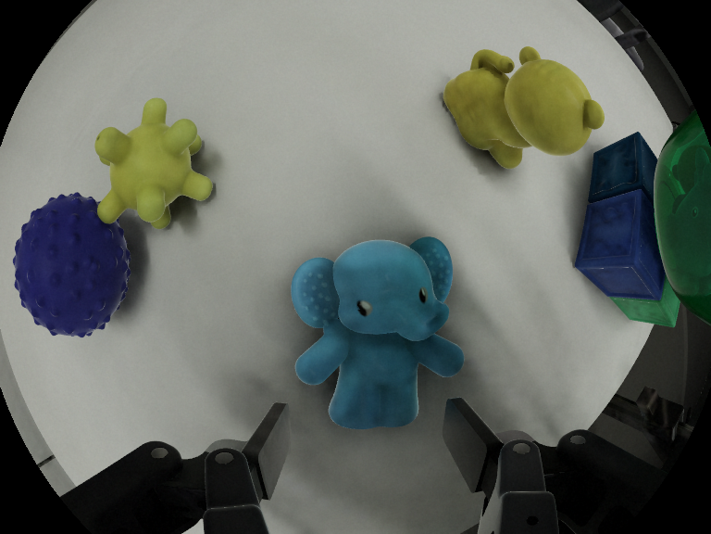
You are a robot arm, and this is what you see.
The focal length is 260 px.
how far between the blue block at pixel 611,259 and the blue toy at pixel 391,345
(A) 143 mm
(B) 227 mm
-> (A)
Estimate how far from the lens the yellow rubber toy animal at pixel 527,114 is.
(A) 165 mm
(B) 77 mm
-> (B)
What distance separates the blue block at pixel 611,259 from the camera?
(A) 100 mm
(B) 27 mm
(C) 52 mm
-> (A)
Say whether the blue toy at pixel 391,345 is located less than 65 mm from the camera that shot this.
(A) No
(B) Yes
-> (A)
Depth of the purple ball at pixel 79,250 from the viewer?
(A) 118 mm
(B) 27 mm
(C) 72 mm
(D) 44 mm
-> (C)
